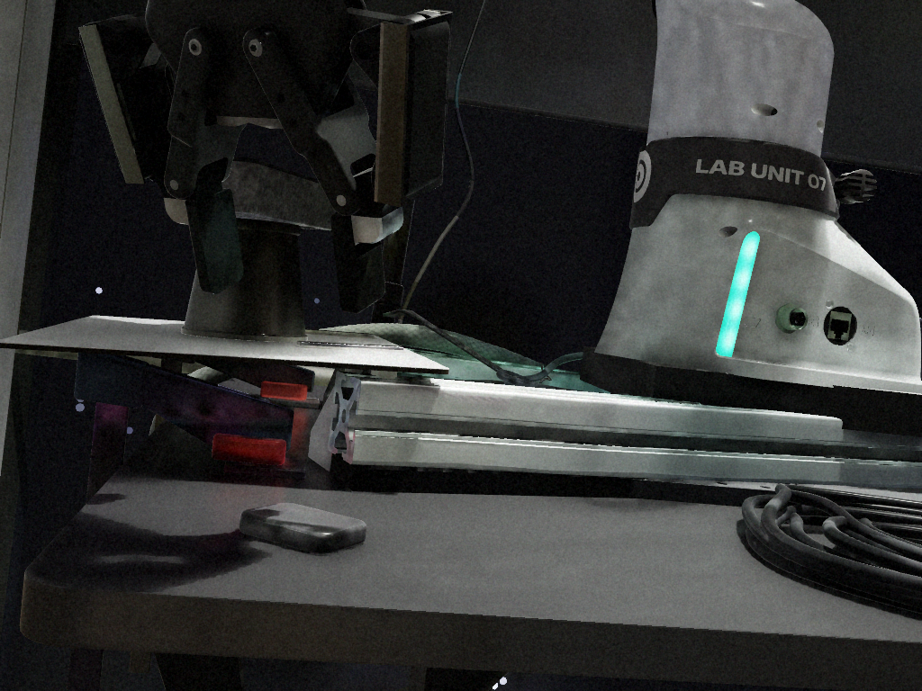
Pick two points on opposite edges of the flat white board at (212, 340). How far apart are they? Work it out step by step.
True size ≈ 20.1 cm
Endpoints: (33, 330), (417, 353)
Apparent size = √((417 - 33)² + (353 - 330)²) = 385 px
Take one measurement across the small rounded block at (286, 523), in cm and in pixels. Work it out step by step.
True size ≈ 4.5 cm
Endpoints: (242, 512), (361, 542)
Apparent size = √((361 - 242)² + (542 - 512)²) = 123 px
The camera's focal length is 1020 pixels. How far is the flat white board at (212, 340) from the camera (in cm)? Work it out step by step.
Depth = focal length · true size / apparent size = 1020 · 20.1 / 385 = 53.3 cm
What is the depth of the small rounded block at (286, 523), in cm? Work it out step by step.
Depth = focal length · true size / apparent size = 1020 · 4.5 / 123 = 37.3 cm
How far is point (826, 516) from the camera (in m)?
0.502
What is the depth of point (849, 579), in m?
0.384
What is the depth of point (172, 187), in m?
0.386
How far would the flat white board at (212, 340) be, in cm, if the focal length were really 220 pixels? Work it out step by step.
Depth = focal length · true size / apparent size = 220 · 20.1 / 385 = 11.5 cm
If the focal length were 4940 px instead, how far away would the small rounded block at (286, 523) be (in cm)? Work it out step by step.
Depth = focal length · true size / apparent size = 4940 · 4.5 / 123 = 180.7 cm
